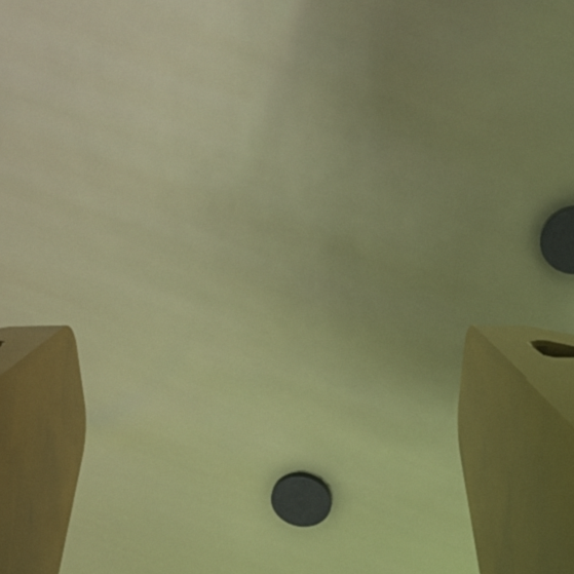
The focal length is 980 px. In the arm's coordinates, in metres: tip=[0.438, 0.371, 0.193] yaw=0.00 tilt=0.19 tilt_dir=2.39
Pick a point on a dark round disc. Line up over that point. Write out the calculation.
Dark round disc: pixel (568, 245)
Where the gripper would land: (378, 54)
Offset right in the image ≈ 0.052 m
Offset up in the image ≈ -0.049 m
Image right, in the arm's axes = (cos(yaw), sin(yaw)) = (cos(0.00), sin(0.00)) = (1.000, 0.000)
Image up, in the arm's axes = (-sin(yaw), cos(yaw)) = (0.000, 1.000)
Move = offset right × image right + offset up × image up = 0.052 × (1.000, 0.000) + (-0.049) × (0.000, 1.000) = (0.052, -0.049) m
Target = tip + move = (0.438, 0.371) + (0.052, -0.049) = (0.490, 0.322) m
Length of the move = √(0.052² + (-0.049)²) = 0.071 m
Lined up already (within 0.02 m)? 0.071 ≥ 0.02, so no
